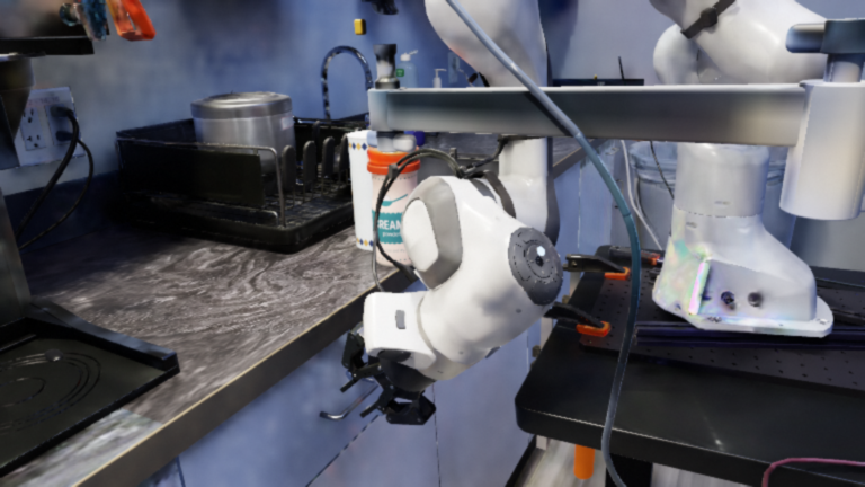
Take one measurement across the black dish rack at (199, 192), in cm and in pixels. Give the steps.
True size ~ 41.9 cm
Edges: (124, 204), (348, 179)
Apparent size = sqrt((348 - 124)**2 + (204 - 179)**2) = 225 px
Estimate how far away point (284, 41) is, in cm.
149.2
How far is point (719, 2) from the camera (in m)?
0.66
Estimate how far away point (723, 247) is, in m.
0.78
